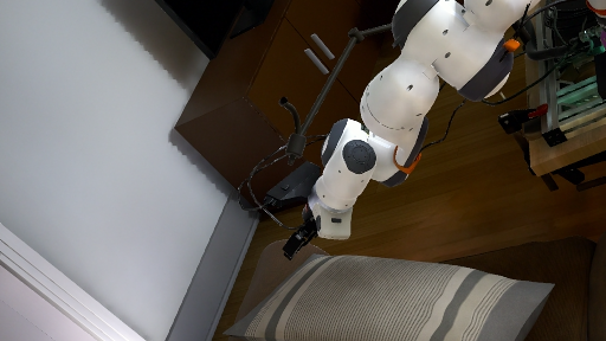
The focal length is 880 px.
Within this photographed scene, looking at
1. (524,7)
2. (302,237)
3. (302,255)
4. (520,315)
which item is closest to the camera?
(524,7)

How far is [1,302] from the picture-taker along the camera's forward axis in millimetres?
2891

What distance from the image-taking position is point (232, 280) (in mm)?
3662

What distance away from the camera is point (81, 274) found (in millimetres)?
3139

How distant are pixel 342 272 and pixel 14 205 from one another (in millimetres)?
1565

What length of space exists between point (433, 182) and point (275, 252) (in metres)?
1.223

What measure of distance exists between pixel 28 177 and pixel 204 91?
0.859 metres

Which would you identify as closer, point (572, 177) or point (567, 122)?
point (567, 122)

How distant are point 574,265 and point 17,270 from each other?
1.876m

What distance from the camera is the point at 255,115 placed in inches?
133.47

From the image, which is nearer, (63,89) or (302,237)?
(302,237)

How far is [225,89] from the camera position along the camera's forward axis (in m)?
3.506

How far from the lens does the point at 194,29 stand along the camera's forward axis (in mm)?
3524

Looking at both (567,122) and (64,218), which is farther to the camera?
(64,218)

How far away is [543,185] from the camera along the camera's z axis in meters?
2.858

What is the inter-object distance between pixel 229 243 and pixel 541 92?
209.9cm

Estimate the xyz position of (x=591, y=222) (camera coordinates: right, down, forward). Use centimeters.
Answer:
(85.8, 15.3, 261.5)

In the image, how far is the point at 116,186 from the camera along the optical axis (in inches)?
132.62

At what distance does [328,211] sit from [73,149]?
1767mm

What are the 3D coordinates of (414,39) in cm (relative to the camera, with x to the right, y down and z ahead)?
(18.3, -21.3, 143.4)

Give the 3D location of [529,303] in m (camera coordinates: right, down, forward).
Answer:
(0.445, 0.262, 1.725)

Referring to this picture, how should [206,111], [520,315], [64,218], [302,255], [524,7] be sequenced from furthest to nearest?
[206,111] → [64,218] → [302,255] → [520,315] → [524,7]

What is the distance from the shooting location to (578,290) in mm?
1835
